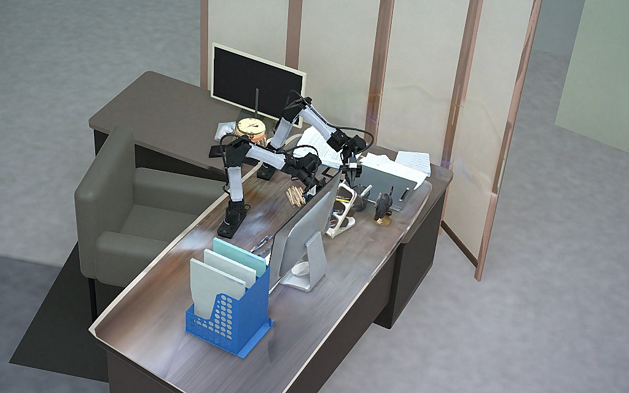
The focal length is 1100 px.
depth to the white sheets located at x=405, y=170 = 5.37 m.
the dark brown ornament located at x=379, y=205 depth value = 4.92 m.
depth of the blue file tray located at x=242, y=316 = 4.26 m.
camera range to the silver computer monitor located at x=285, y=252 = 4.44 m.
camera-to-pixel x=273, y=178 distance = 5.25 m.
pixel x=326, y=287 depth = 4.69 m.
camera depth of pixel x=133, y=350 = 4.34 m.
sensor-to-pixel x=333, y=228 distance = 4.93 m.
